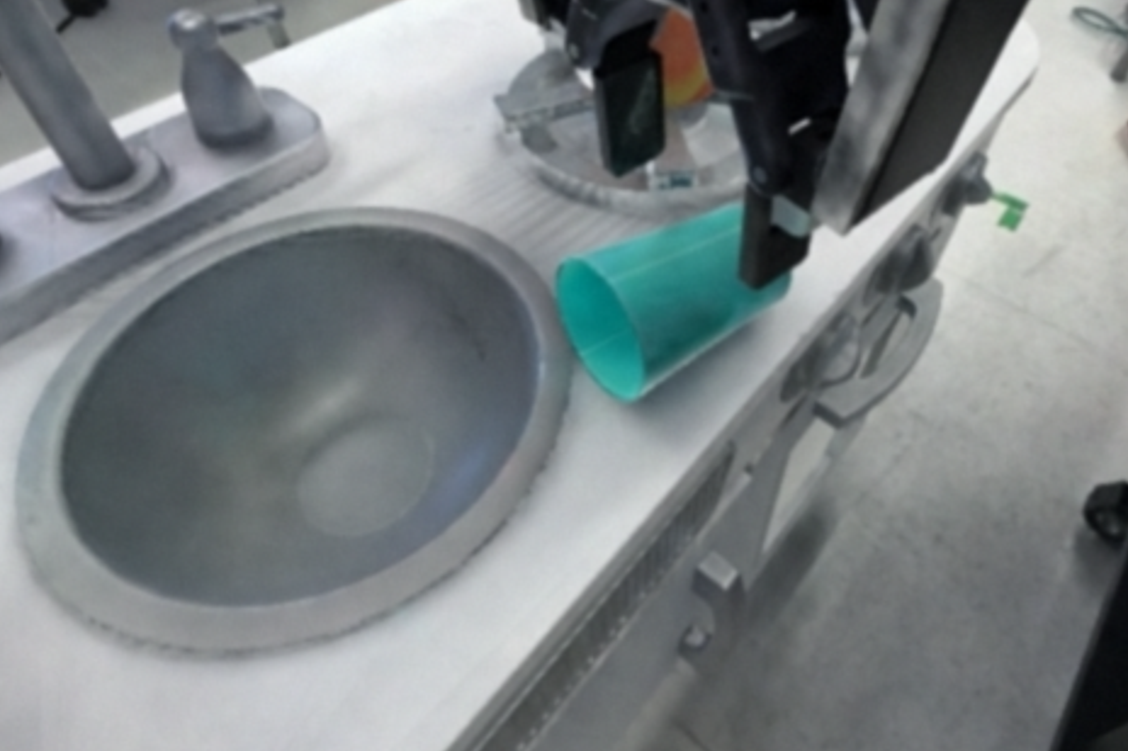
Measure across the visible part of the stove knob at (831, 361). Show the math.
True size ≈ 3.6 cm
Endpoints: (812, 391), (857, 322)
Apparent size = √((857 - 812)² + (391 - 322)²) = 82 px
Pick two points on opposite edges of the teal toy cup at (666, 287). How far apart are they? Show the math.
True size ≈ 4.2 cm
Endpoints: (633, 238), (707, 347)
Apparent size = √((707 - 633)² + (347 - 238)²) = 132 px
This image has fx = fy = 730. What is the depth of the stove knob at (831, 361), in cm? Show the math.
Distance from the camera = focal length × true size / apparent size = 730 × 3.6 / 82 = 32.0 cm
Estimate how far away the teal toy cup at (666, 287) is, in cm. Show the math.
Distance from the camera = focal length × true size / apparent size = 730 × 4.2 / 132 = 23.2 cm
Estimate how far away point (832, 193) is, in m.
0.147
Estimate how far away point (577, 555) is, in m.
0.205
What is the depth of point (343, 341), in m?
0.305
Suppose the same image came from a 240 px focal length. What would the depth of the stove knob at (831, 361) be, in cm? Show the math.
Distance from the camera = focal length × true size / apparent size = 240 × 3.6 / 82 = 10.5 cm
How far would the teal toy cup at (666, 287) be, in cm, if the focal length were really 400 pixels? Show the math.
Distance from the camera = focal length × true size / apparent size = 400 × 4.2 / 132 = 12.7 cm
